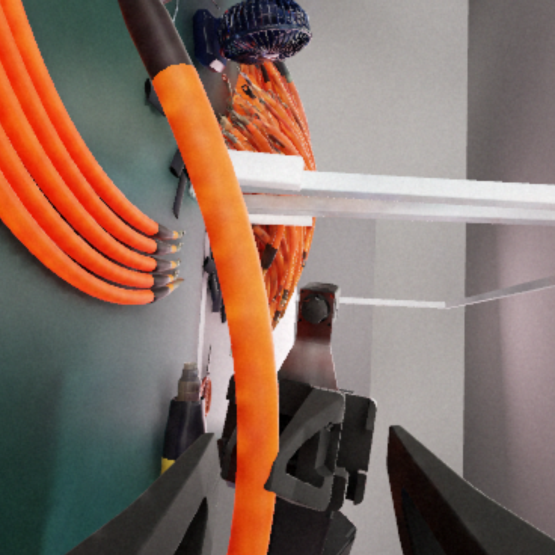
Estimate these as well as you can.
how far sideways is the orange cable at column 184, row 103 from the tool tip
left by 43 millimetres
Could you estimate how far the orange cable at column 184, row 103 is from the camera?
about 155 millimetres
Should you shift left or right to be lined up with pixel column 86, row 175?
left
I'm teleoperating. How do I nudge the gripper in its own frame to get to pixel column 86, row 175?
left by 202 millimetres / up by 30 millimetres / forward by 330 millimetres
